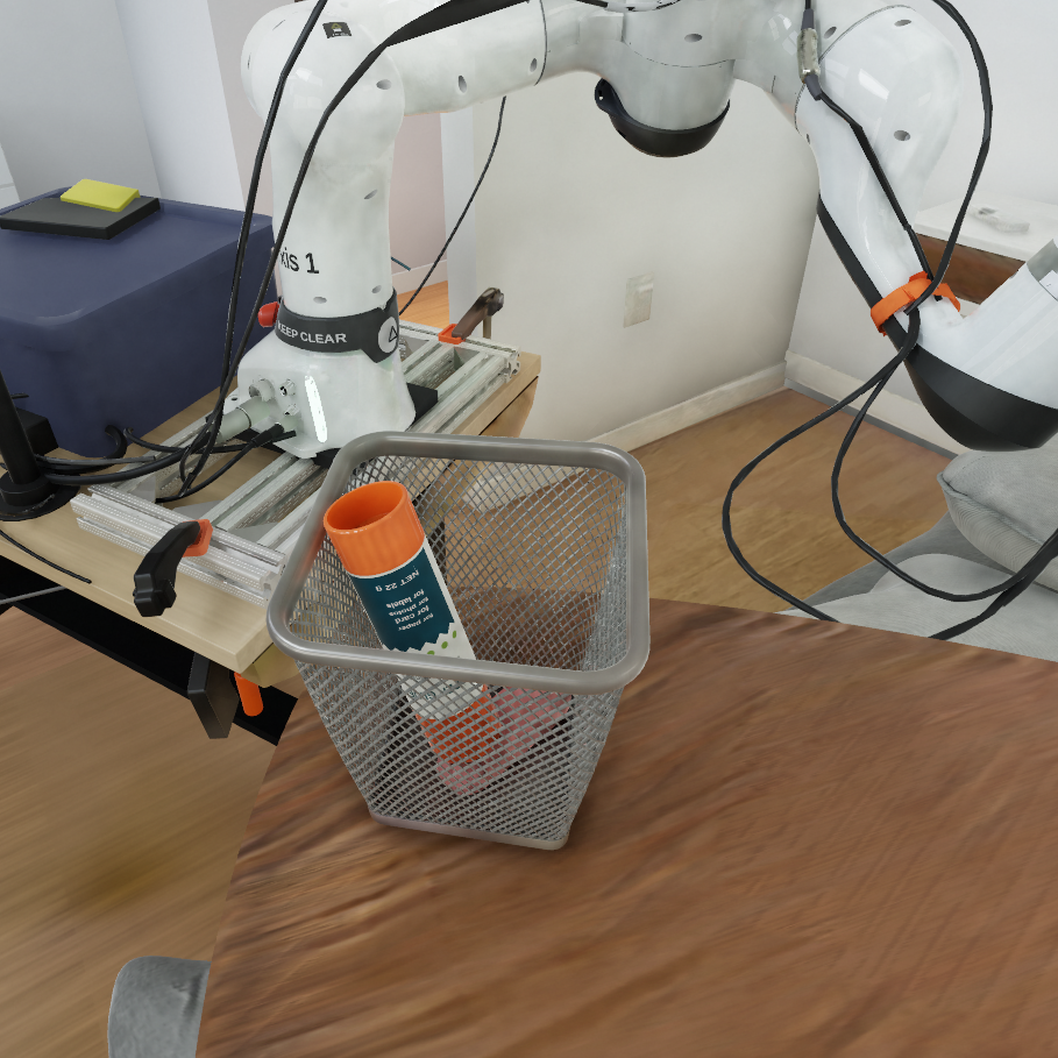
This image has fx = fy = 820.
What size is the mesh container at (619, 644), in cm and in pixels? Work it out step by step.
Physical size ≈ 13.3 cm
Edge pixels: (446, 834), (468, 435)
Size in pixels = sqrt((468 - 446)^2 + (834 - 435)^2) = 400 px
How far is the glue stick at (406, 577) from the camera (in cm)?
25.1
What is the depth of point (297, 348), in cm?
82.2
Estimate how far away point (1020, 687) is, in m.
0.31
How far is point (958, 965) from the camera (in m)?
0.24
